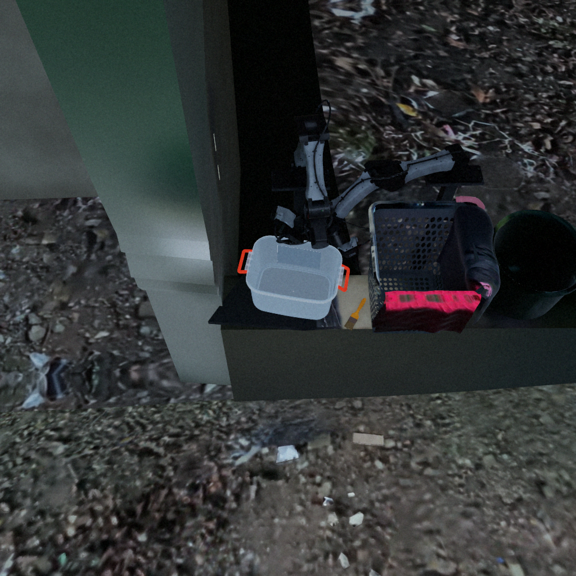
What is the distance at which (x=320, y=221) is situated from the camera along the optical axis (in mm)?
2010

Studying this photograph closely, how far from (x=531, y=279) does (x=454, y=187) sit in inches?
17.29

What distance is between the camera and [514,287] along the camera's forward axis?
2079mm

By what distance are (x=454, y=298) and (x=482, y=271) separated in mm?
124

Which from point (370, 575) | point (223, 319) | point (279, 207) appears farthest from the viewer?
point (370, 575)

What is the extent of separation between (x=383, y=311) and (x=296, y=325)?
38.8 centimetres

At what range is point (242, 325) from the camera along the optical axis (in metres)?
2.241

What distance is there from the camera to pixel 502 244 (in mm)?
2354

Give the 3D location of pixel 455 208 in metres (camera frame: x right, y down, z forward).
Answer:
(0.537, -0.255, 2.046)

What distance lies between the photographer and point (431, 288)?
2322 mm

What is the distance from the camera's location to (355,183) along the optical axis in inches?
84.13

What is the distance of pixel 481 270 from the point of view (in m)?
1.904

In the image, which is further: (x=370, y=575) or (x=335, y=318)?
(x=370, y=575)

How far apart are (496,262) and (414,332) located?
41.5 centimetres

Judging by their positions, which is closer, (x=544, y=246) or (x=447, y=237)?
(x=447, y=237)

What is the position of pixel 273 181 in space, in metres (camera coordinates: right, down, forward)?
(-0.053, -0.382, 2.291)

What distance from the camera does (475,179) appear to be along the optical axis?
7.580ft
